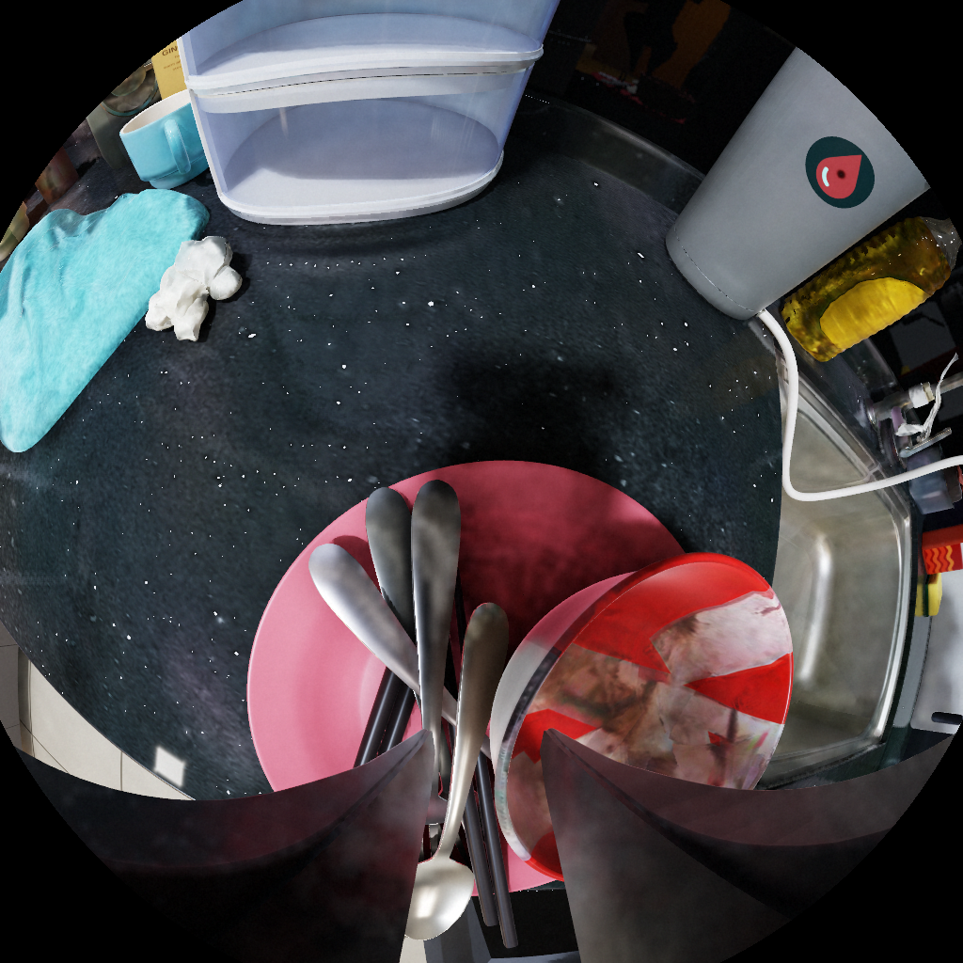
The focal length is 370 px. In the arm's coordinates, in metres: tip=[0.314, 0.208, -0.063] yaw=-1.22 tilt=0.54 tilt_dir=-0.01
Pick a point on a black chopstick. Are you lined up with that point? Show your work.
Black chopstick: pixel (485, 805)
Spot straight below the gripper: (465, 698)
Gap right in the picture ≈ 0.009 m
Gap up in the picture ≈ -0.059 m
Picture right, in the arm's axes = (cos(yaw), sin(yaw)) = (cos(-1.22), sin(-1.22)) = (0.344, -0.939)
Picture up, in the arm's axes = (-sin(yaw), cos(yaw)) = (0.939, 0.344)
Move = gap right · picture right + gap up · picture up = 0.009 · (0.344, -0.939) + (-0.059) · (0.939, 0.344) = (-0.052, -0.029) m
Target = tip + move = (0.314, 0.208) + (-0.052, -0.029) = (0.262, 0.179) m
Distance to move = √((-0.052)² + (-0.029)²) = 0.060 m
Lined up (within 0.02 m)? 0.060 ≥ 0.02, so no
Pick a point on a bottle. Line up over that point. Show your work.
Bottle: pixel (847, 305)
Spot straight below the gripper: (465, 698)
Gap right in the picture ≈ 0.358 m
Gap up in the picture ≈ 0.260 m
Picture right, in the arm's axes = (cos(yaw), sin(yaw)) = (cos(-1.22), sin(-1.22)) = (0.344, -0.939)
Picture up, in the arm's axes = (-sin(yaw), cos(yaw)) = (0.939, 0.344)
Move = gap right · picture right + gap up · picture up = 0.358 · (0.344, -0.939) + 0.260 · (0.939, 0.344) = (0.367, -0.247) m
Target = tip + move = (0.314, 0.208) + (0.367, -0.247) = (0.681, -0.039) m
Distance to move = √(0.367² + (-0.247)²) = 0.442 m
Already lined up (within 0.02 m)? 0.442 ≥ 0.02, so no
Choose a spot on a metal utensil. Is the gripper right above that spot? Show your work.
Metal utensil: pixel (431, 536)
Spot straight below the gripper: (465, 698)
Gap right in the picture ≈ -0.012 m
Gap up in the picture ≈ 0.060 m
Picture right, in the arm's axes = (cos(yaw), sin(yaw)) = (cos(-1.22), sin(-1.22)) = (0.344, -0.939)
Picture up, in the arm's axes = (-sin(yaw), cos(yaw)) = (0.939, 0.344)
Move = gap right · picture right + gap up · picture up = -0.012 · (0.344, -0.939) + 0.060 · (0.939, 0.344) = (0.052, 0.032) m
Target = tip + move = (0.314, 0.208) + (0.052, 0.032) = (0.366, 0.240) m
Distance to move = √(0.052² + 0.032²) = 0.061 m
Lined up (within 0.02 m)? 0.061 ≥ 0.02, so no
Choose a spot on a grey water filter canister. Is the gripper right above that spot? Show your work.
Grey water filter canister: pixel (741, 254)
Spot straight below the gripper: (465, 698)
Gap right in the picture ≈ 0.194 m
Gap up in the picture ≈ 0.253 m
Picture right, in the arm's axes = (cos(yaw), sin(yaw)) = (cos(-1.22), sin(-1.22)) = (0.344, -0.939)
Picture up, in the arm's axes = (-sin(yaw), cos(yaw)) = (0.939, 0.344)
Move = gap right · picture right + gap up · picture up = 0.194 · (0.344, -0.939) + 0.253 · (0.939, 0.344) = (0.304, -0.095) m
Target = tip + move = (0.314, 0.208) + (0.304, -0.095) = (0.618, 0.113) m
Distance to move = √(0.304² + (-0.095)²) = 0.318 m
Lined up (within 0.02 m)? 0.318 ≥ 0.02, so no
